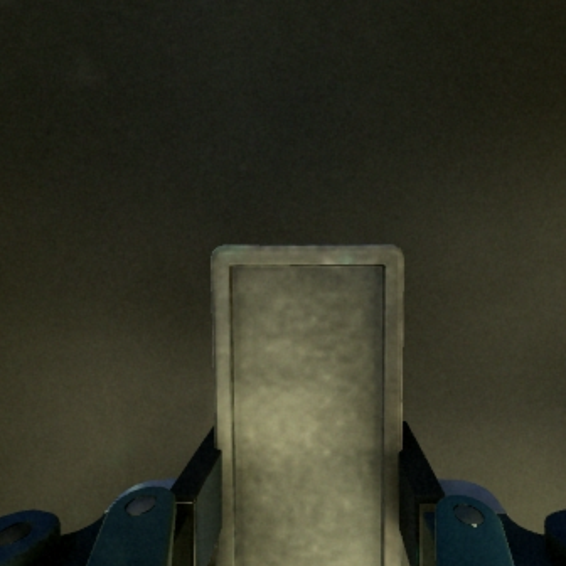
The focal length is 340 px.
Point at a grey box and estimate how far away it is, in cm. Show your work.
Location: (285, 304)
Edges: (213, 427), (402, 427)
Size in the image = 402 - 213 = 189 px
True size: about 4.9 cm
Distance = focal length * true size / size in the image = 340 * 4.9 / 189 = 8.8 cm
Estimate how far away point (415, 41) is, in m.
0.19
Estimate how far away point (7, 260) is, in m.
0.19
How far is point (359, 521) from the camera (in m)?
0.09
